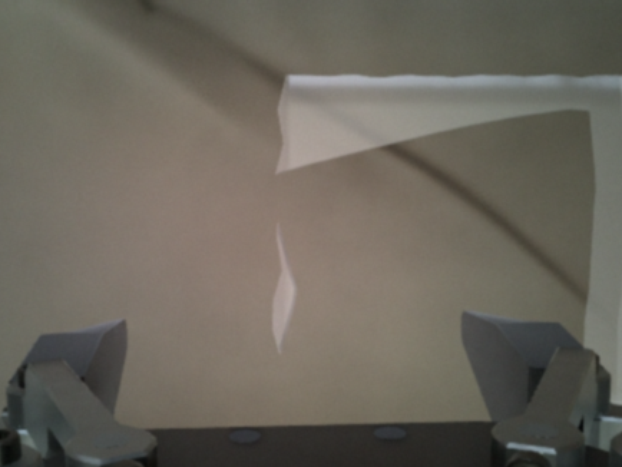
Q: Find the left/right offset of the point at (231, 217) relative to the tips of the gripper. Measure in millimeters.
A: 16 mm left.
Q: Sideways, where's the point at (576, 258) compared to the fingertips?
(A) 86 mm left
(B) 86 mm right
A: (B)
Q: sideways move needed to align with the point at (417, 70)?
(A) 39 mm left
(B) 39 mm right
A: (B)
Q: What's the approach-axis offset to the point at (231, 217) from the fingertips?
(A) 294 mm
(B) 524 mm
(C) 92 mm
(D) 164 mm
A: (C)
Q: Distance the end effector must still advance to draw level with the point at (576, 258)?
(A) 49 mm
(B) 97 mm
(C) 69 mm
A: (C)
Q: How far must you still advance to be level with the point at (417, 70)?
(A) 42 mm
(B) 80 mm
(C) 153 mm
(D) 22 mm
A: (B)
